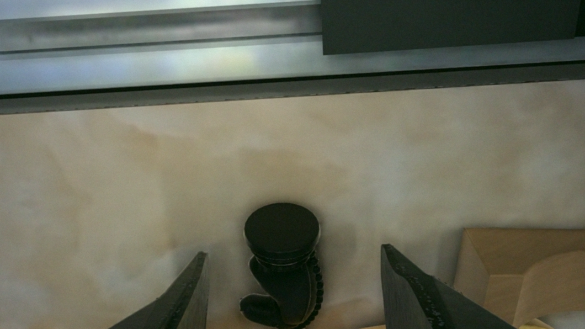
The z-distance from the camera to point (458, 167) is 0.16 m.
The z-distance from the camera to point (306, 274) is 0.16 m.
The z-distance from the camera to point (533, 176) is 0.16 m.
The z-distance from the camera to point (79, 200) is 0.17 m.
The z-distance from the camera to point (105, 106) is 0.15 m.
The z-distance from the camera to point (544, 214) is 0.17 m.
